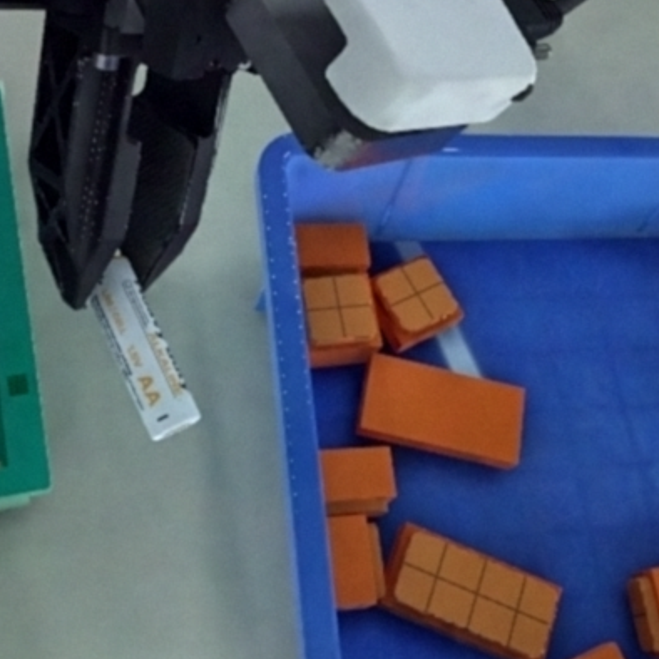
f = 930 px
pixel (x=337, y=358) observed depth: 14.8 inches
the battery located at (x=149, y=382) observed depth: 9.5 inches
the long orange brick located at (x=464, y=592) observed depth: 13.6 inches
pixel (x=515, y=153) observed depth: 14.5 inches
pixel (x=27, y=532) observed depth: 13.3 inches
